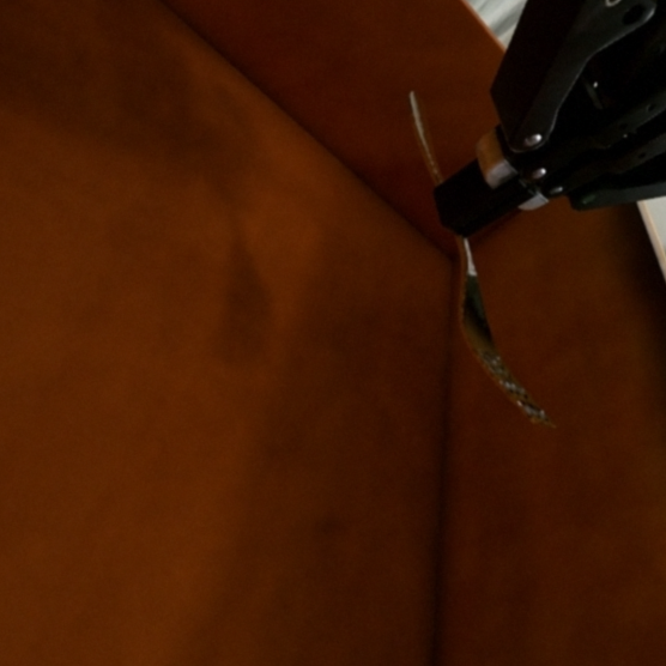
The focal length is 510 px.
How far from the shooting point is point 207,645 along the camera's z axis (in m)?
0.164

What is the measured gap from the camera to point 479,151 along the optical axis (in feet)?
0.659

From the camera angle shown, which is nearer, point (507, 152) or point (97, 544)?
point (97, 544)

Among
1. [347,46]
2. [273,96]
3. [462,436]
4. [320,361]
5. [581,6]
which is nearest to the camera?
[581,6]

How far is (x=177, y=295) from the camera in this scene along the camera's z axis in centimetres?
22.0

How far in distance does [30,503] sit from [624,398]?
0.728ft

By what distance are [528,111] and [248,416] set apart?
0.153m

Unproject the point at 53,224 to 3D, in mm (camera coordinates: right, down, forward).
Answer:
(-105, -41, 199)

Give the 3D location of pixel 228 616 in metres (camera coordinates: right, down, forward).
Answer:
(-0.035, 0.095, 0.172)

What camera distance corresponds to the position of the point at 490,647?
0.654 feet

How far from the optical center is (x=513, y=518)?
22.5 centimetres

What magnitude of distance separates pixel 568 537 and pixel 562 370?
0.083 m

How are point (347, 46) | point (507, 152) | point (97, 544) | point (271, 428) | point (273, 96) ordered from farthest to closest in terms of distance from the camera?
1. point (273, 96)
2. point (347, 46)
3. point (271, 428)
4. point (507, 152)
5. point (97, 544)

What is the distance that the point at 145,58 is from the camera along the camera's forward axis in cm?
27.8

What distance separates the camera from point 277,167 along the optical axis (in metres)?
0.309

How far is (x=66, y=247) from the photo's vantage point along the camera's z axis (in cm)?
19.8

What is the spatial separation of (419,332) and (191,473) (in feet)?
0.601

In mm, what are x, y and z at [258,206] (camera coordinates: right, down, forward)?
(-40, -68, 281)

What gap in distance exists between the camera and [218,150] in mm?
281

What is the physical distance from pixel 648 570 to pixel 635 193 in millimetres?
146

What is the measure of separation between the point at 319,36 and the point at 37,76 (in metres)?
0.157

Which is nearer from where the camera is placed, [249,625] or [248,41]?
[249,625]
